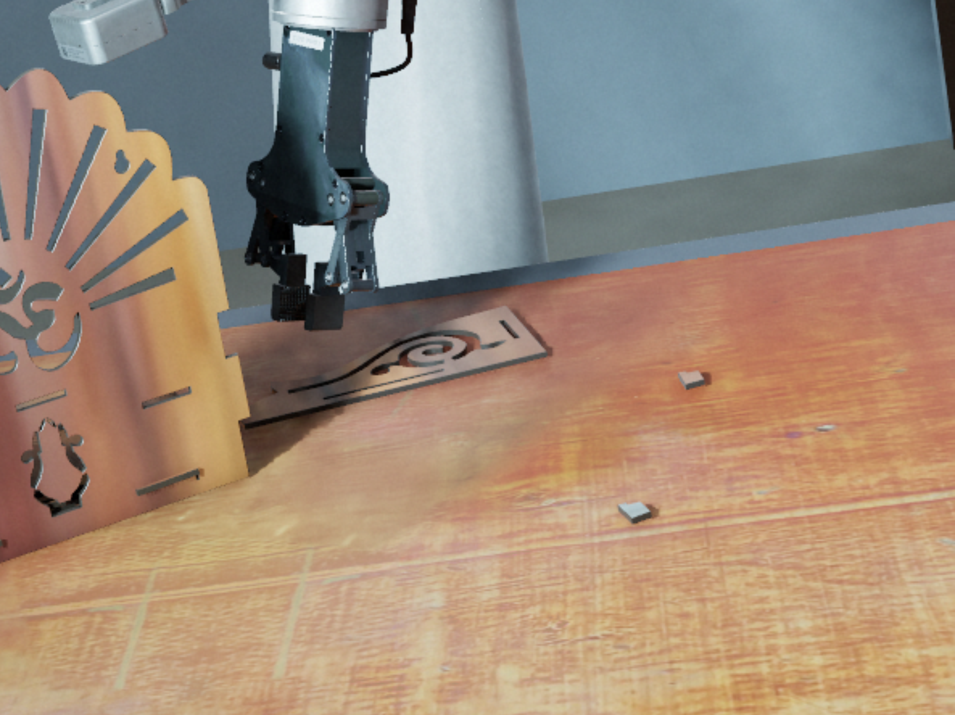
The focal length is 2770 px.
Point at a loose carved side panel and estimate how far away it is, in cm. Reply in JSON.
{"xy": [450, 367], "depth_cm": 139.6}
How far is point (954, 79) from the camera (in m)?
3.120
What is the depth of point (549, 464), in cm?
125.8
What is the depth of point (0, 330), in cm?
125.5
